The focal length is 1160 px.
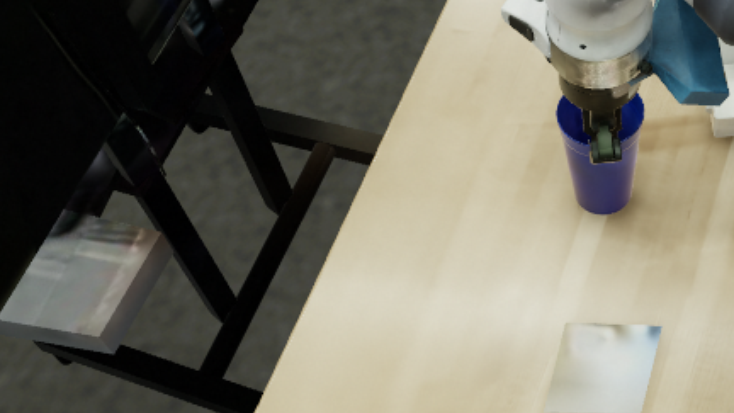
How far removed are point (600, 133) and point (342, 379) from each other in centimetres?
39.8

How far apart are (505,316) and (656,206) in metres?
0.21

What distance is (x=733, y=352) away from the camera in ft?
3.86

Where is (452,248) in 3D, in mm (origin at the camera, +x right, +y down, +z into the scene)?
(97, 48, 1302)

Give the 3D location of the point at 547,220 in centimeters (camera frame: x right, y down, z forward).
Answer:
(20.4, 1.5, 129.9)

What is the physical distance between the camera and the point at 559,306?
123.9cm

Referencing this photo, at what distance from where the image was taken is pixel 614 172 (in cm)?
120.7

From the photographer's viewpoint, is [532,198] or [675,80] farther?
[532,198]

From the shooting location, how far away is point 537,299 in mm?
1248

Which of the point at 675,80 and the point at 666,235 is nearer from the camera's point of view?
the point at 675,80

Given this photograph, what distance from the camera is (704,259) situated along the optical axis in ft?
4.06

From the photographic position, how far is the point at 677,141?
132.3 centimetres

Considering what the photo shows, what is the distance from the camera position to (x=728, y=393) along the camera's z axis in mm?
1153

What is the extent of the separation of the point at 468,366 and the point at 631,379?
0.17m

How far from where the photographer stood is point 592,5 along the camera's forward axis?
871 millimetres

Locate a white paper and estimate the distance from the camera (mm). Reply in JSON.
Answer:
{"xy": [610, 362], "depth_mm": 1191}

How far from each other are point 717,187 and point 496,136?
260 millimetres
